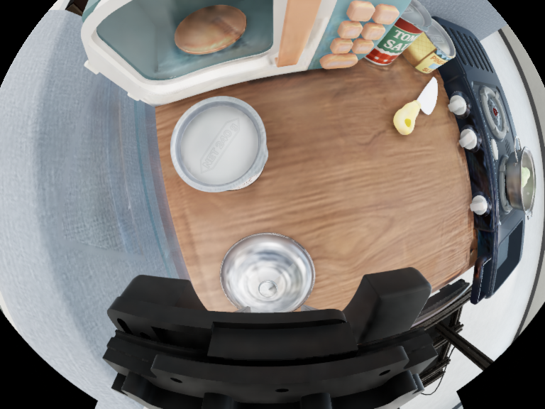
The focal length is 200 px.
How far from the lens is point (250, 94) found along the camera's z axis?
178mm

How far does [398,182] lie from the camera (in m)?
0.190

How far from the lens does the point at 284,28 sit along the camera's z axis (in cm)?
9.2

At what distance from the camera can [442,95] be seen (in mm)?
186

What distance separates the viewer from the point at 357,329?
0.169ft

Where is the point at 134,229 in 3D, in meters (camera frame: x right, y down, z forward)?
(-0.267, 0.049, 0.331)

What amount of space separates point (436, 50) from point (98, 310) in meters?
0.552

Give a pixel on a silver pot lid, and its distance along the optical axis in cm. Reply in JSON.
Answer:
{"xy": [288, 285], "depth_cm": 17.8}

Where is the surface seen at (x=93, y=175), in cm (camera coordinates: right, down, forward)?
(-29.0, -4.7, 23.9)

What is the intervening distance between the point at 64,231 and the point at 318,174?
326mm

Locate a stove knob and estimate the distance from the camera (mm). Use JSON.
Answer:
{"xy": [470, 138], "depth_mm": 165}

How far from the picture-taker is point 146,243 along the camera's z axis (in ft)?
1.184

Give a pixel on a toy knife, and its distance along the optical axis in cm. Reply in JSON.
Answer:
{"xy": [403, 126], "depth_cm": 17.1}

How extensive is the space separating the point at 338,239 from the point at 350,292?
0.212 feet

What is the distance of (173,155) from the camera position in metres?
0.125

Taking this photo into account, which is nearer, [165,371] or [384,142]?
[165,371]

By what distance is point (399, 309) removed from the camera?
4.4 centimetres

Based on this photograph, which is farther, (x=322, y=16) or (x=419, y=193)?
(x=419, y=193)

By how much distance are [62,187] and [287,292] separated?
12.64 inches
